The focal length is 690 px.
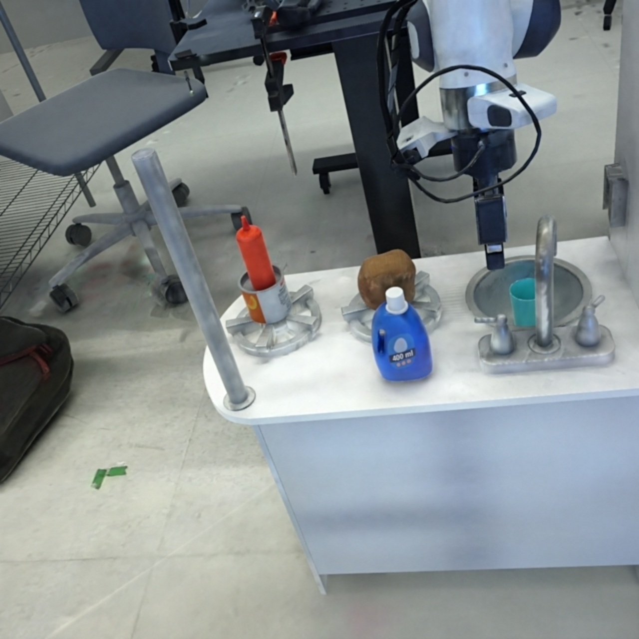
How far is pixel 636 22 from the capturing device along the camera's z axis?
74.0 cm

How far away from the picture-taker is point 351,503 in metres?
0.977

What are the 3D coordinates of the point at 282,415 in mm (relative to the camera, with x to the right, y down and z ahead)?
(-46, 119, 860)

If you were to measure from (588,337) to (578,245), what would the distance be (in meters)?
0.232

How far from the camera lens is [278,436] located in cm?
89.5

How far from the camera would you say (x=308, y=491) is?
968 millimetres

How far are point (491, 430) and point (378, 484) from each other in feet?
0.606

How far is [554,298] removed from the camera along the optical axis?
979 mm

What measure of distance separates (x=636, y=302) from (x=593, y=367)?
13.0 centimetres

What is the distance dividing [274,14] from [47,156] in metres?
0.835

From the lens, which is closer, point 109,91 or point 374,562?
point 374,562

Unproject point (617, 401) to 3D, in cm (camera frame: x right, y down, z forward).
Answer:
(34.6, 9.5, 80.0)

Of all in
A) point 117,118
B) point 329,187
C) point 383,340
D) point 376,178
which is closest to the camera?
point 383,340

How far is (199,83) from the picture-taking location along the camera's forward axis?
1815 mm

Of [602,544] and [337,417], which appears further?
[602,544]

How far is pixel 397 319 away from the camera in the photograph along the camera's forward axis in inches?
31.44

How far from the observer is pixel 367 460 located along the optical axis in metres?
0.911
